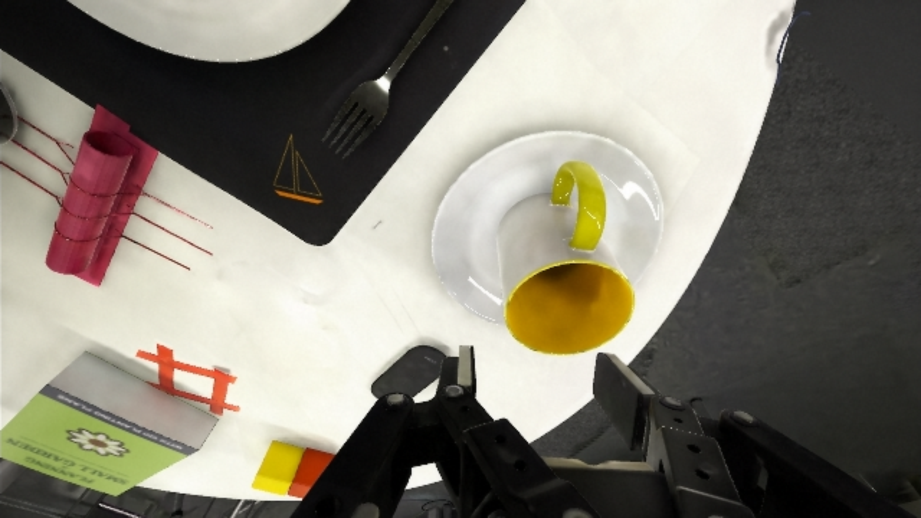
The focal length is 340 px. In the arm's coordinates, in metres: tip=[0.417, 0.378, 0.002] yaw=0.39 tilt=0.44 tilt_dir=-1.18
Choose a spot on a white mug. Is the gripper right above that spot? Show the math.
White mug: at (563, 268)
Spot straight below the gripper: (518, 287)
Error right in the picture: about 0.056 m
Error up in the picture: about -0.046 m (measured parallel to the ground, though from here the point appears above the landing spot)
Picture right, in the arm's axes = (cos(yaw), sin(yaw)) = (cos(0.39), sin(0.39)) = (0.925, 0.380)
Picture up, in the arm's axes = (-sin(yaw), cos(yaw)) = (-0.380, 0.925)
Move = error right * picture right + error up * picture up = 0.056 * (0.925, 0.380) + (-0.046) * (-0.380, 0.925) = (0.069, -0.021) m
Target = tip + move = (0.417, 0.378) + (0.069, -0.021) = (0.486, 0.357) m
Length of the move = sqrt(0.069^2 + (-0.021)^2) = 0.072 m
Lined up (within 0.02 m)? 0.072 >= 0.02, so no
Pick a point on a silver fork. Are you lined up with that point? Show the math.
Silver fork: at (370, 95)
Spot straight below the gripper: (518, 287)
Error right in the picture: about -0.105 m
Error up in the picture: about 0.086 m
Picture right, in the arm's axes = (cos(yaw), sin(yaw)) = (cos(0.39), sin(0.39)) = (0.925, 0.380)
Picture up, in the arm's axes = (-sin(yaw), cos(yaw)) = (-0.380, 0.925)
Move = error right * picture right + error up * picture up = -0.105 * (0.925, 0.380) + 0.086 * (-0.380, 0.925) = (-0.130, 0.040) m
Target = tip + move = (0.417, 0.378) + (-0.130, 0.040) = (0.287, 0.418) m
Length of the move = sqrt((-0.130)^2 + 0.040^2) = 0.136 m
Lined up (within 0.02 m)? 0.136 >= 0.02, so no
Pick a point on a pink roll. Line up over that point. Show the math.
Pink roll: at (104, 167)
Spot straight below the gripper: (518, 287)
Error right in the picture: about -0.302 m
Error up in the picture: about 0.031 m
Picture right, in the arm's axes = (cos(yaw), sin(yaw)) = (cos(0.39), sin(0.39)) = (0.925, 0.380)
Picture up, in the arm's axes = (-sin(yaw), cos(yaw)) = (-0.380, 0.925)
Move = error right * picture right + error up * picture up = -0.302 * (0.925, 0.380) + 0.031 * (-0.380, 0.925) = (-0.291, -0.086) m
Target = tip + move = (0.417, 0.378) + (-0.291, -0.086) = (0.126, 0.292) m
Length of the move = sqrt((-0.291)^2 + (-0.086)^2) = 0.303 m
Lined up to begin with (within 0.02 m)? 0.303 >= 0.02, so no
